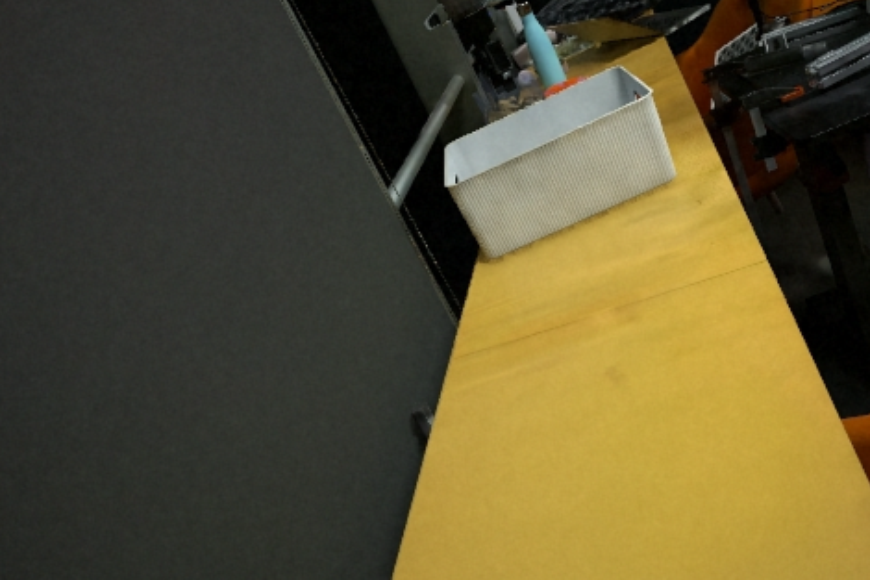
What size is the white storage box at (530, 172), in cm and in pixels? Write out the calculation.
Actual span ≈ 36.5 cm
Opposite edges: (457, 205), (658, 116)
Span in pixels = sqrt((658 - 457)^2 + (205 - 116)^2) = 220 px
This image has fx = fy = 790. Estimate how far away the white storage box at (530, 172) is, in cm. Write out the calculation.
Distance from the camera = focal length * actual span / span in pixels = 790 * 36.5 / 220 = 131.1 cm
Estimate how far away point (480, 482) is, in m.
0.87
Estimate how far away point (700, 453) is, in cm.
76.1
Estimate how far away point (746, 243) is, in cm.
106.2
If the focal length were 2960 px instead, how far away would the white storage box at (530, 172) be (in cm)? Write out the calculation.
Distance from the camera = focal length * actual span / span in pixels = 2960 * 36.5 / 220 = 491.1 cm
